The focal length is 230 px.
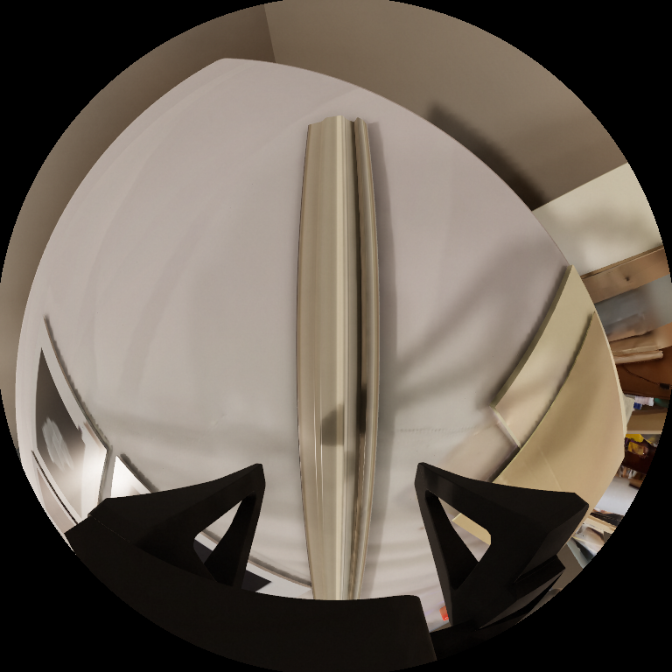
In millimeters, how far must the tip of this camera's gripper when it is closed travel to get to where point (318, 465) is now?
24

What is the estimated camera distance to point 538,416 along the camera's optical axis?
117 millimetres

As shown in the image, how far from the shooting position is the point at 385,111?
12.7 centimetres

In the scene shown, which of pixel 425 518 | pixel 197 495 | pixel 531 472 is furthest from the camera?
pixel 531 472

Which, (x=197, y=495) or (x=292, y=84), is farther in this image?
(x=292, y=84)

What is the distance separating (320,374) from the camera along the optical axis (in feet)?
0.374

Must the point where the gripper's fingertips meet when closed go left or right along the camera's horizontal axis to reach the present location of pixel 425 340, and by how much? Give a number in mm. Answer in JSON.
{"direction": "right", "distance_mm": 48}

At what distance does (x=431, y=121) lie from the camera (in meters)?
0.597

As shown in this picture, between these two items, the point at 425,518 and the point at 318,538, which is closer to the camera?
the point at 425,518

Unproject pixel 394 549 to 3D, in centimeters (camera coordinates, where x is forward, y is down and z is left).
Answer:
(12.2, 16.2, -4.4)

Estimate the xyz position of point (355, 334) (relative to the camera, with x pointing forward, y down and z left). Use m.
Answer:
(0.117, -0.001, -0.010)

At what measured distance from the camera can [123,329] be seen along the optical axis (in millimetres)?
123

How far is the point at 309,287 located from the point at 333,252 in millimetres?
22

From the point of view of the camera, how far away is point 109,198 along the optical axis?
12.4 cm

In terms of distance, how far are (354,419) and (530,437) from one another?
0.421 ft

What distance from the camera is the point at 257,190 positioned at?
0.411ft

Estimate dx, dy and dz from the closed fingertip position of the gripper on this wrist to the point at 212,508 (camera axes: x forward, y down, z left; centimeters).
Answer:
(-4.7, -1.6, 3.8)

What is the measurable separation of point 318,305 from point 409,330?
0.169ft

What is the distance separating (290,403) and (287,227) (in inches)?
3.98

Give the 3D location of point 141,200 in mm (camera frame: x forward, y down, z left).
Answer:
(124, -113, 163)

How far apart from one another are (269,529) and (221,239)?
0.199m

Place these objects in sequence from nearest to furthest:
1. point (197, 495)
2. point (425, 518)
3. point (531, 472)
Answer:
point (197, 495) → point (425, 518) → point (531, 472)

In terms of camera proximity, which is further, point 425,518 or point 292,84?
point 292,84

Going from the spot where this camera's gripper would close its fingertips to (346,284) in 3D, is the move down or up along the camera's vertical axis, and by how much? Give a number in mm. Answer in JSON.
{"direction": "up", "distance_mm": 91}

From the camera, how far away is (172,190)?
125 mm

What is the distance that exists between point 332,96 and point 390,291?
187 millimetres

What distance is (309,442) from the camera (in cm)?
11.8
